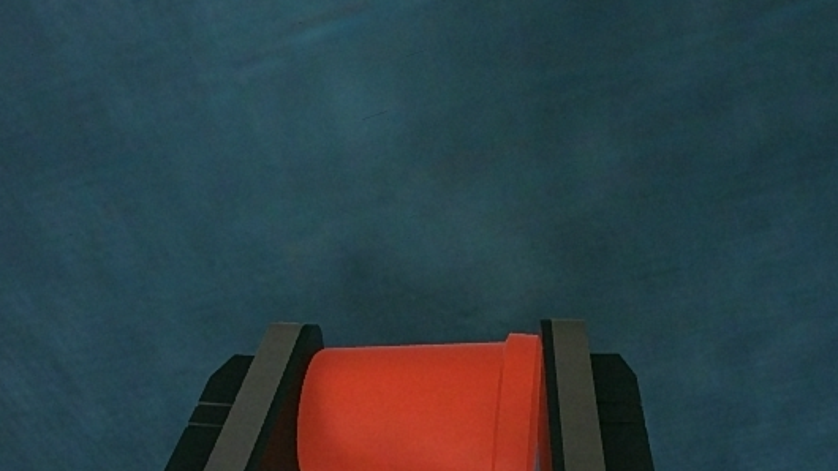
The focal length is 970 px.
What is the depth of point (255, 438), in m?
0.125
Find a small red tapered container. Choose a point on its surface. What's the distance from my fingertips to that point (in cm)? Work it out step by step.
Where the fingertips would meet: at (425, 388), depth ≈ 14.9 cm
Small red tapered container: at (389, 416), depth ≈ 13.6 cm
Ahead = object depth - fingertip depth = 13.6 - 14.9 = -1.3 cm
Right of the fingertips ≈ -0.4 cm
Down from the fingertips ≈ 0.2 cm
Distance = sqrt(ahead^2 + right^2 + down^2) = sqrt((-1.3)^2 + (-0.4)^2 + 0.2^2) = 1.4 cm
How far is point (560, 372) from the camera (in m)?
0.135
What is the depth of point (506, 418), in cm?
13.2
